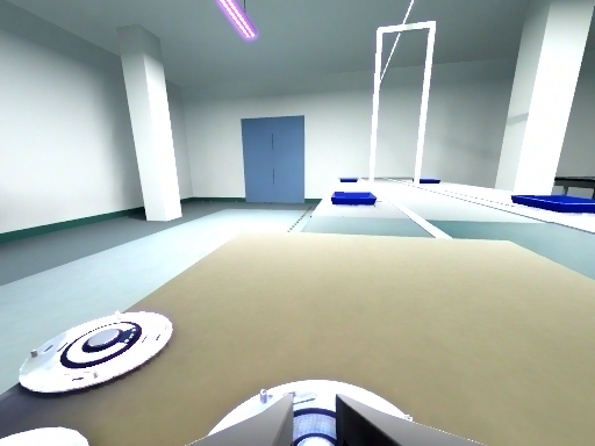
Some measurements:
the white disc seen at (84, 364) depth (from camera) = 15.2 cm
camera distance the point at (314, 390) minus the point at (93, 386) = -3.6 cm
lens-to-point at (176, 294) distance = 24.6 cm
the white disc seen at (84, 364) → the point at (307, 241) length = 32.0 cm
